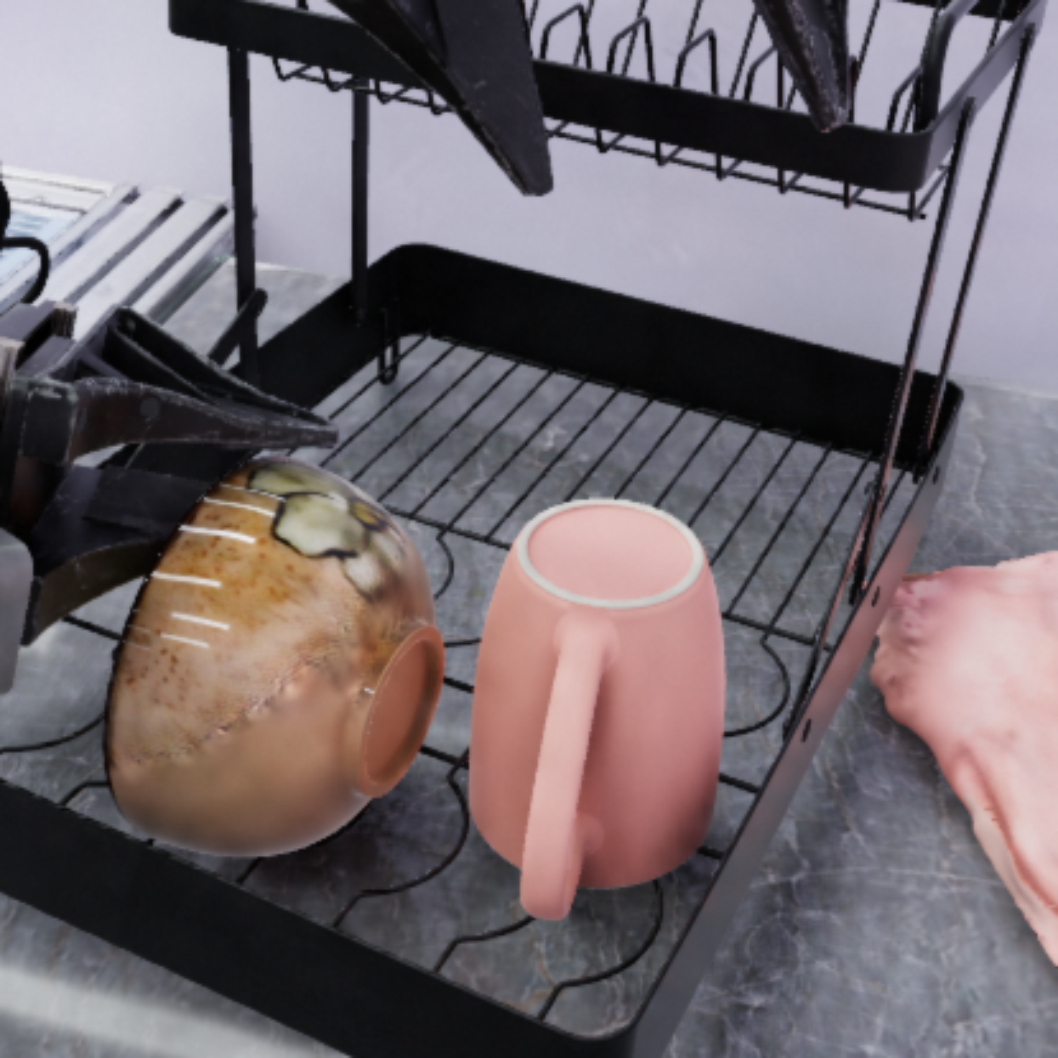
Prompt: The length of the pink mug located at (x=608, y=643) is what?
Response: Somewhere around 123 millimeters.

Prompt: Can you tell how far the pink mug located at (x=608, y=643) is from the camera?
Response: It's about 486 millimeters away.

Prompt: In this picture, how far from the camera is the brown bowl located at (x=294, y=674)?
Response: Maybe 482 millimeters.

